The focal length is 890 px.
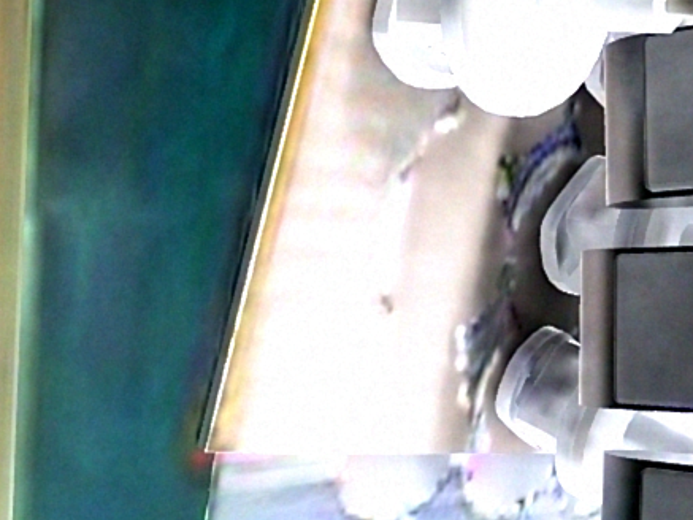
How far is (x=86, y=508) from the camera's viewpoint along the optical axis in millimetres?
140

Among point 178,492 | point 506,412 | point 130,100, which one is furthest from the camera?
point 506,412

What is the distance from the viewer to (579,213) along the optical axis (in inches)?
7.44

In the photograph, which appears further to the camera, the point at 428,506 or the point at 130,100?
the point at 428,506

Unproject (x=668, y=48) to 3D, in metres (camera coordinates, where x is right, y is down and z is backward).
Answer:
(0.053, -0.035, -0.151)

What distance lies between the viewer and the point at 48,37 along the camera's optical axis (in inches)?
4.72

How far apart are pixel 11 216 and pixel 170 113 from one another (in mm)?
29

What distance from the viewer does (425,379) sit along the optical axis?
182 millimetres

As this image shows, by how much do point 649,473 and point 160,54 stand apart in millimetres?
103

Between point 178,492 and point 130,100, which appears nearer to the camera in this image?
point 130,100

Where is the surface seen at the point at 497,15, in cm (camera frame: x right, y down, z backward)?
(2.2, -3.6, -13.2)

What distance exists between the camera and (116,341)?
0.450ft

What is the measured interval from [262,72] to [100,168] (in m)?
0.032

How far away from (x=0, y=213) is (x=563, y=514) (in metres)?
0.175

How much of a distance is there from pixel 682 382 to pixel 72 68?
0.109 metres

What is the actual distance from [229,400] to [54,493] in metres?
0.032

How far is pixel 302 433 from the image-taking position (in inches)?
6.40

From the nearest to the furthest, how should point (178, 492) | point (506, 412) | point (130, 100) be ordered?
point (130, 100) < point (178, 492) < point (506, 412)

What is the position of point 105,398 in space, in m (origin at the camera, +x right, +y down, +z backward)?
(-0.038, 0.022, -0.138)

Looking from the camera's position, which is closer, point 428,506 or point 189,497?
point 189,497

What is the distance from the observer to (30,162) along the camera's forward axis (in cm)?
12.2

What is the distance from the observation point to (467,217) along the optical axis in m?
0.179

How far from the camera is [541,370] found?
0.198m
